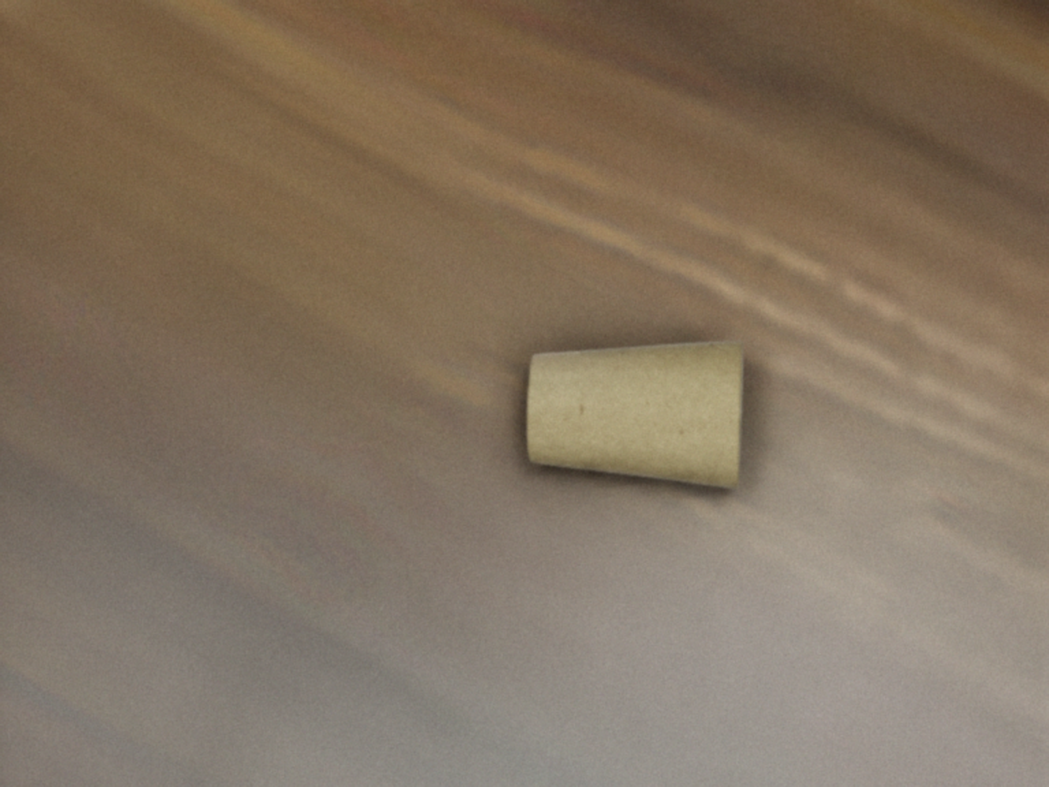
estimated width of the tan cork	0.018 m.
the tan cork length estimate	0.031 m.
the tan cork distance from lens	0.344 m.
